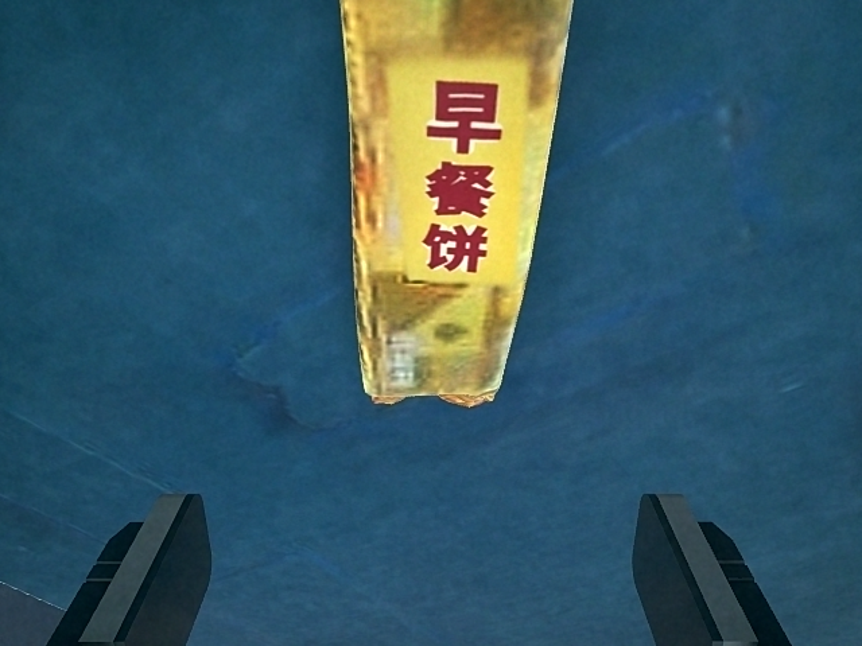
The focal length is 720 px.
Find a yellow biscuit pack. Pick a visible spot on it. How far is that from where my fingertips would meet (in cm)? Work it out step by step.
Where the fingertips would meet: at (421, 509), depth ≈ 14.8 cm
Yellow biscuit pack: at (454, 128), depth ≈ 19.5 cm
Forward = object depth - fingertip depth = 19.5 - 14.8 = 4.7 cm
Right of the fingertips ≈ 0.8 cm
Down from the fingertips ≈ -9.2 cm
Total distance = sqrt(forward^2 + right^2 + down^2) = sqrt(4.7^2 + 0.8^2 + (-9.2)^2) = 10.4 cm
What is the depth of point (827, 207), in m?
0.271
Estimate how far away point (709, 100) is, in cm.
23.8
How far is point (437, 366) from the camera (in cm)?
26.6
